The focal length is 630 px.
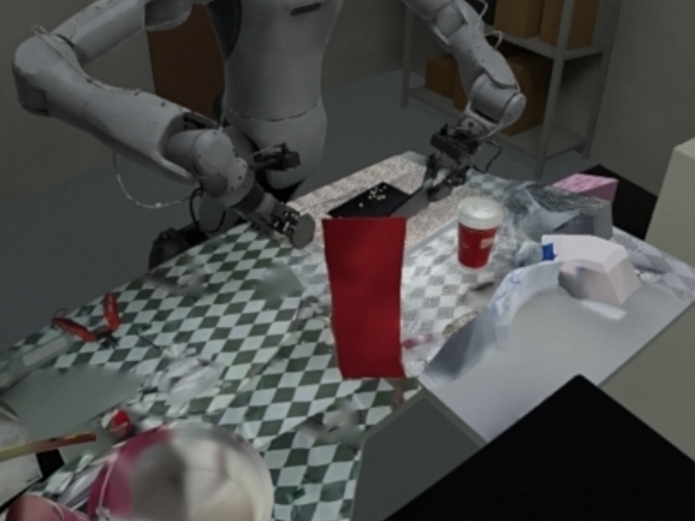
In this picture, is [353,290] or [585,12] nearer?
[353,290]

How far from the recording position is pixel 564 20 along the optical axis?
2.434m

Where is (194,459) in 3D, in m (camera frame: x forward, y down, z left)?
(0.811, 0.265, 0.213)

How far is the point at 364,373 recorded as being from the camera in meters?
0.985

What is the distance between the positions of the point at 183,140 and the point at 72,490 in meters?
0.542

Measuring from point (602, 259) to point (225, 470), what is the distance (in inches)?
29.96

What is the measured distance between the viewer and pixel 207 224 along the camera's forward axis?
179.8cm

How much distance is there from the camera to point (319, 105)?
1.425m

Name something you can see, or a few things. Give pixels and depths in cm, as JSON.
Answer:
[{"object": "white crumpled tissue", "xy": [190, 373], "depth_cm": 97.8}, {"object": "pink cup", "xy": [36, 516], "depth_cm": 65.3}, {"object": "red paper carrier bag", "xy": [358, 283], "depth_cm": 92.1}, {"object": "round tapered container", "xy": [162, 517], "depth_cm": 75.4}]

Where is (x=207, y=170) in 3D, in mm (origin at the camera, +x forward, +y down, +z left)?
(926, -136, 211)

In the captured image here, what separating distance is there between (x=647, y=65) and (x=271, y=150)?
6.858ft

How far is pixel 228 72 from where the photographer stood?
4.318 feet

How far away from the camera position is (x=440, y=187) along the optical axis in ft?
4.007

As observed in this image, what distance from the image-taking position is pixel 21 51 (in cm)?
88.9

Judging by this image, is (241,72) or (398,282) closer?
(398,282)

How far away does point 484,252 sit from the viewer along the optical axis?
117.4 cm

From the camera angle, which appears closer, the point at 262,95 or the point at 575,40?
the point at 262,95

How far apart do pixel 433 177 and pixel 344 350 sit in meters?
0.466
